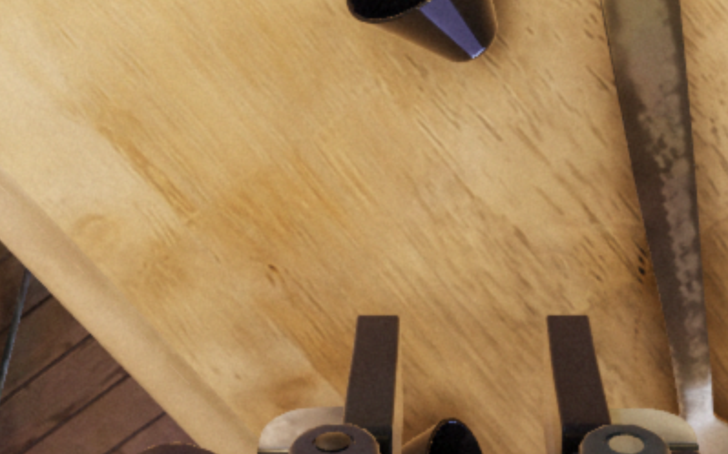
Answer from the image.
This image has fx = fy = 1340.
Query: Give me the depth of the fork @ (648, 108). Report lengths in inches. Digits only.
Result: 12.8
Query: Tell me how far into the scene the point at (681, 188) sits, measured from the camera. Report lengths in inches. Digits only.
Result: 13.0
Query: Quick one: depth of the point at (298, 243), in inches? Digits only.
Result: 13.7
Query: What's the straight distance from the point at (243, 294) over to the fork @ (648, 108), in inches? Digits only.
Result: 4.5
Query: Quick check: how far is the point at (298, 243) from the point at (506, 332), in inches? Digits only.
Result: 2.4
